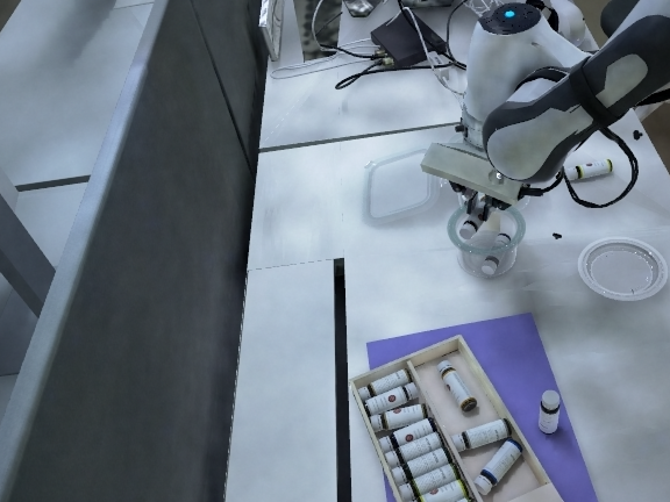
Distance of the spot at (354,263) from the lens? Tell me briefly. -> It's 116.4cm away.
Need to know the nearer one: the spot at (429,378) or the white bottle near (585,169). Tell me briefly. -> I'd say the spot at (429,378).
Depth reading at the spot at (543,88)? Tell me briefly. -> Estimated at 72.3cm.
Guess how far the spot at (499,166) is from the lens. Tell me briefly. -> 74.5cm, roughly.
The spot at (354,263) and the spot at (658,133): distance? Tell me briefly. -> That's roughly 165.7cm.
what is distance of the spot at (22,378) to the camera
Tell me briefly. -> It's 58.7cm away.
